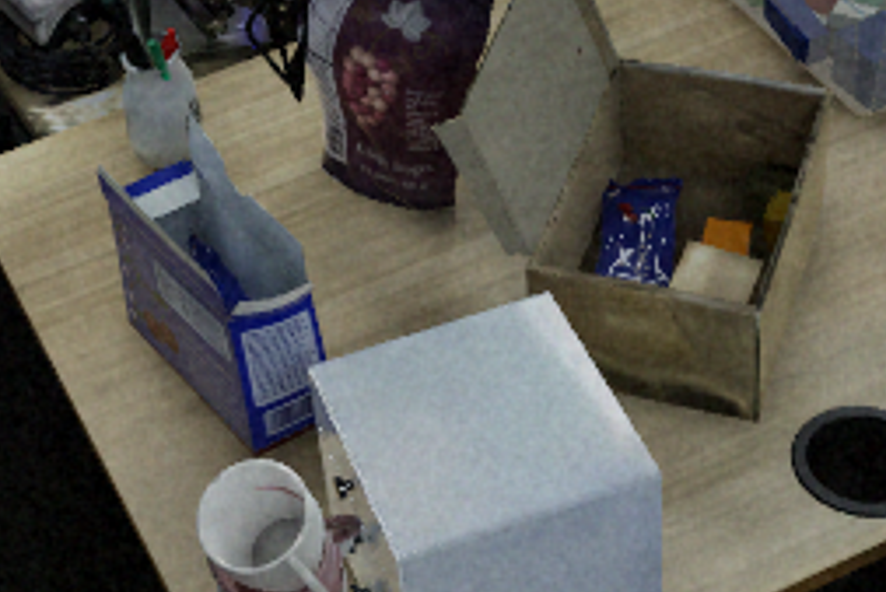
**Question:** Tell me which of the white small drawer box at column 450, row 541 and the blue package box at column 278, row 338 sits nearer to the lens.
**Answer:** The white small drawer box.

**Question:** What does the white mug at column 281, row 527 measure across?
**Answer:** ~67 millimetres.

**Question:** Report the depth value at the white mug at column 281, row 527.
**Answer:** ~1140 millimetres.

